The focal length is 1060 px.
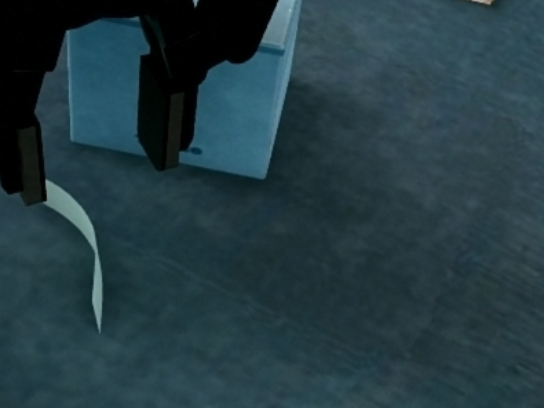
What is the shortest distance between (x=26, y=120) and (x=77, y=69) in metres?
0.090

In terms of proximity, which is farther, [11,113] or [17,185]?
[17,185]

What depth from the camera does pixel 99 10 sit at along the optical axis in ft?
1.038

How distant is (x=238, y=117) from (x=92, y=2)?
0.117m

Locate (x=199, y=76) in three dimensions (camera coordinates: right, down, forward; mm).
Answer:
(-24, -41, 350)

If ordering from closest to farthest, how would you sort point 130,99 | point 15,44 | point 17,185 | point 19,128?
point 15,44 < point 19,128 < point 17,185 < point 130,99

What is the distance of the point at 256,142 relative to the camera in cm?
42.9

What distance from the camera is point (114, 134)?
0.438m

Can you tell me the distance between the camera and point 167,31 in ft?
1.068

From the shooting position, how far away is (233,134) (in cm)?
42.7

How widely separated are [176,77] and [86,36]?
7.3 centimetres

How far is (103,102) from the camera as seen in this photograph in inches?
16.81

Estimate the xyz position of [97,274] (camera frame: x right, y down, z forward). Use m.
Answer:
(-0.063, 0.025, 0.383)

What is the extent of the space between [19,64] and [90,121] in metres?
0.127

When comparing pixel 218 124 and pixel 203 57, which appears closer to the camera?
pixel 203 57

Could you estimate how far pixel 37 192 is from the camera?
35.6 centimetres

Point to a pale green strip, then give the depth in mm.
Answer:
[53, 197], 414 mm

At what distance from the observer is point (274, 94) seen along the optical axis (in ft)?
1.345
